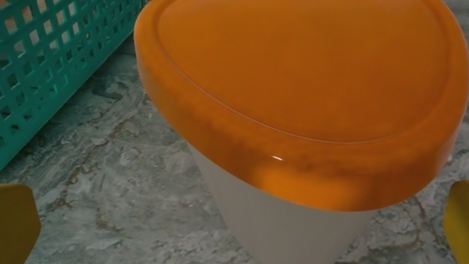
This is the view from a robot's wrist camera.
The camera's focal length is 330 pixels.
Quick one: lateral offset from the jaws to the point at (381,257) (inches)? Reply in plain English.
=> To be in line with the point at (381,257), the fingertips should slide 2.3 inches to the right.
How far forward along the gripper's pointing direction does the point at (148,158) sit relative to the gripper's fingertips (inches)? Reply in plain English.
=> In the gripper's forward direction, the gap from the tips to the point at (148,158) measures 4.2 inches.
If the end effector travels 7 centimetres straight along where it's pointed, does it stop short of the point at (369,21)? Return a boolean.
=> False
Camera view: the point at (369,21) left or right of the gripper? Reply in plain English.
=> To center on the point at (369,21), the arm must translate right.
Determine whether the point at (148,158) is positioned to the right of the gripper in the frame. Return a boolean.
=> False
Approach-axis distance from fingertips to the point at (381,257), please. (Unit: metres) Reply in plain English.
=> Along where the gripper points, the separation between its tips and the point at (381,257) is 0.055 metres.
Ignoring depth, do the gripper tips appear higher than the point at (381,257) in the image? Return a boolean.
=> True.
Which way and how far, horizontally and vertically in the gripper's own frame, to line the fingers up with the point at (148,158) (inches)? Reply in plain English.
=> In the gripper's frame, pointing the fingers straight at the point at (148,158) calls for a shift of 2.4 inches to the left and 1.6 inches down.
